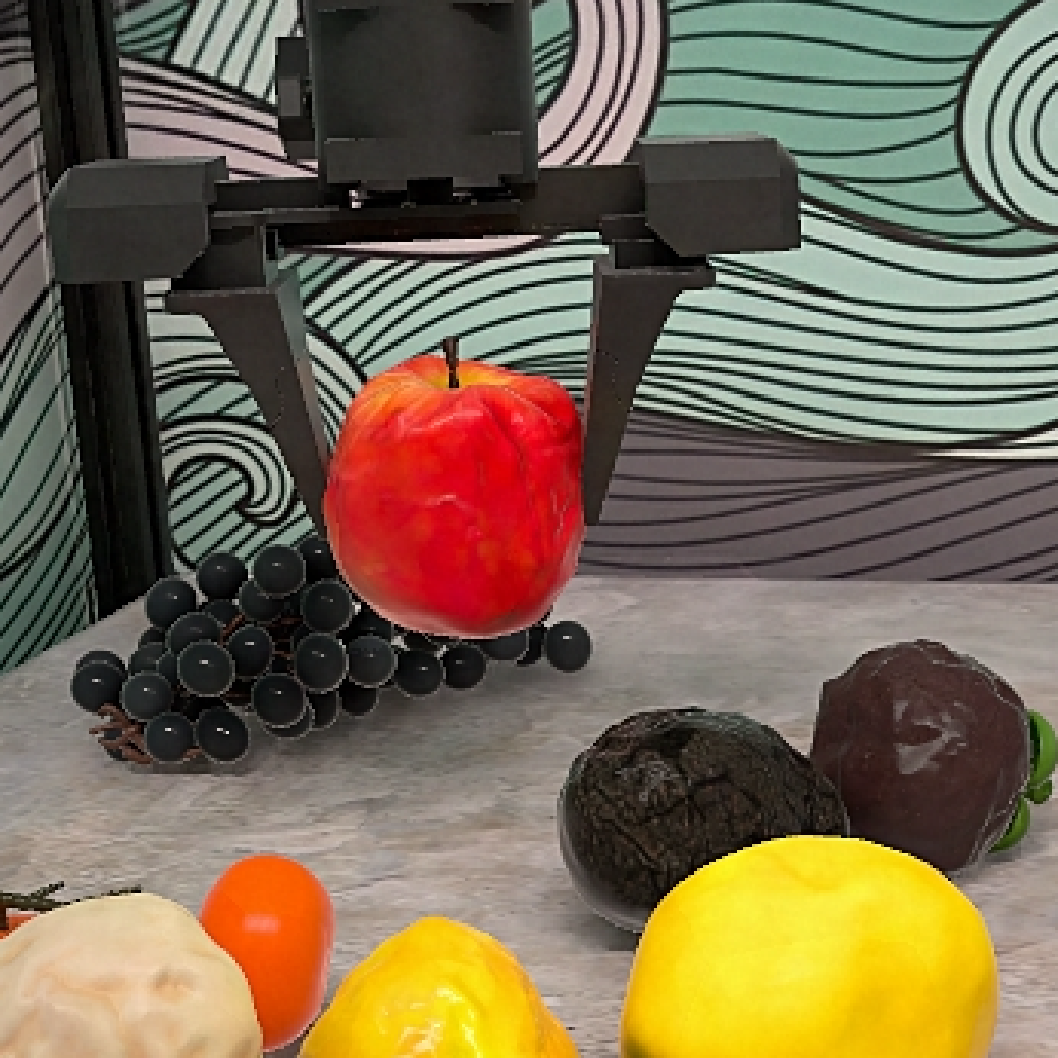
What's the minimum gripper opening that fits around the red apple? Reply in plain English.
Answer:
6.9 cm wide.
